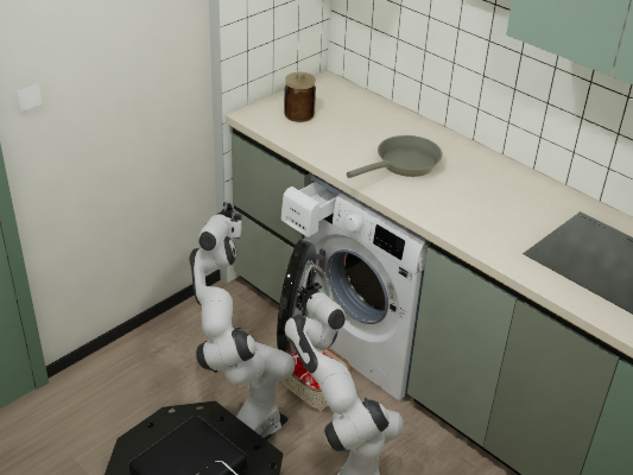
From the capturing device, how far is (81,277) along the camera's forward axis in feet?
12.407

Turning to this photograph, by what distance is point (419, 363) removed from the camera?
367.0 cm

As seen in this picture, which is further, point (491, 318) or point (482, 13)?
point (482, 13)

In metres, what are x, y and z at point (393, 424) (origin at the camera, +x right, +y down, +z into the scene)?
(0.275, 0.666, 3.265)

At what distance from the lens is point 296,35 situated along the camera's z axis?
156.62 inches

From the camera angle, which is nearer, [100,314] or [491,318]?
[491,318]

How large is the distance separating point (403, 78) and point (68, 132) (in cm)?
143.1

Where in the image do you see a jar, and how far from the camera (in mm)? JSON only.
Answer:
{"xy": [296, 92], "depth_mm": 3779}

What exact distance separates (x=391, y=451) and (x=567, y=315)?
1.041 metres

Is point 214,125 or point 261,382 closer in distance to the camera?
point 261,382

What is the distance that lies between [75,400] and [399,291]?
1.433 metres

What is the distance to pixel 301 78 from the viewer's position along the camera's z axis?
3787 mm

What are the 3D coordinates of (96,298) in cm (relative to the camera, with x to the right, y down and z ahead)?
(-94.2, 26.2, 390.6)

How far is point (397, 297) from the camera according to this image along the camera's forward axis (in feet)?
11.855

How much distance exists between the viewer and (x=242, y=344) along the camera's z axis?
3.186 m

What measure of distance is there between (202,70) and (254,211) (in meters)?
0.682

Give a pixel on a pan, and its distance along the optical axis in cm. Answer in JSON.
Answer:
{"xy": [405, 147], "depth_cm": 371.9}

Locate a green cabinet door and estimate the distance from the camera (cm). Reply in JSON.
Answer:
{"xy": [561, 361], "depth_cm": 310.8}

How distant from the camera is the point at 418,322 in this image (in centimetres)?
356.5

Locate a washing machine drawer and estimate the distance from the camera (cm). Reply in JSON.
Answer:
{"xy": [305, 204], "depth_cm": 355.0}

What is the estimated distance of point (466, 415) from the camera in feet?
11.794
